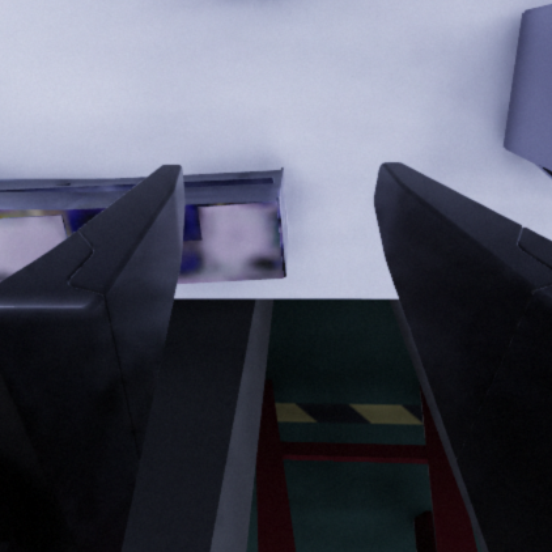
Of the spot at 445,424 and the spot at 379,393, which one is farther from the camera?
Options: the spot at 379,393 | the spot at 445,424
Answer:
the spot at 379,393
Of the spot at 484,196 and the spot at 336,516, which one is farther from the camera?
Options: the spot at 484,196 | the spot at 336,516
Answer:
the spot at 336,516
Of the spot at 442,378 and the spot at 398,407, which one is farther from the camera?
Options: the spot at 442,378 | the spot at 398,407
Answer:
the spot at 398,407
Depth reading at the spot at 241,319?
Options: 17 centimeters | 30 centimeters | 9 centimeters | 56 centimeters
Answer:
56 centimeters
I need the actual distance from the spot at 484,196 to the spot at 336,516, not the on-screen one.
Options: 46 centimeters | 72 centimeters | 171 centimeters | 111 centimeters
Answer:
111 centimeters
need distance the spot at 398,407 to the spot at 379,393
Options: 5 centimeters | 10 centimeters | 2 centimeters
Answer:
5 centimeters
